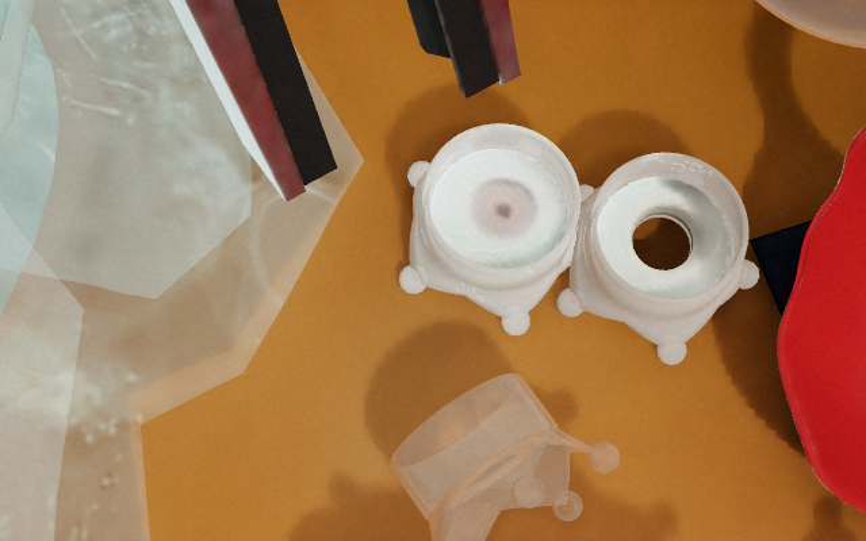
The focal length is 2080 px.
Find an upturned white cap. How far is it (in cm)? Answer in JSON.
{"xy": [702, 207], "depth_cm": 51.7}
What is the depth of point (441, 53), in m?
0.418
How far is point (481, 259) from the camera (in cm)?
51.1
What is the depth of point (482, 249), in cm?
51.2
